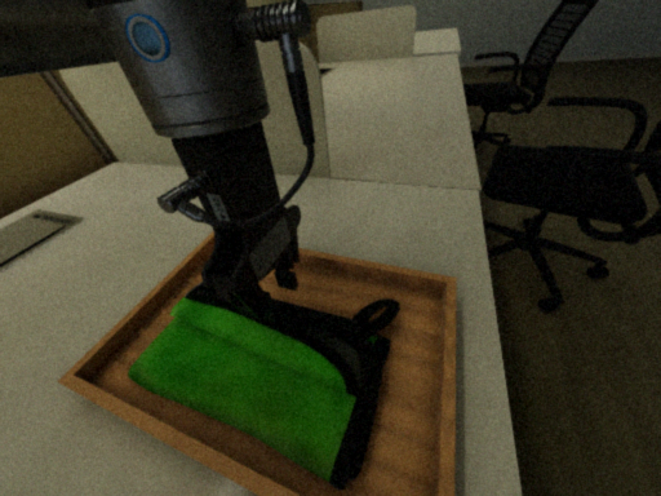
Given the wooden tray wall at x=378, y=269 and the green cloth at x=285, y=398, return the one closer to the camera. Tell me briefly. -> It looks like the green cloth is nearer.
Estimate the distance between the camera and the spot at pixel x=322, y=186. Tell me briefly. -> It's 0.429 m away.
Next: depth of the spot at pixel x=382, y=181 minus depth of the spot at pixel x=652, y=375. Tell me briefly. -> Roughly -0.449 m.
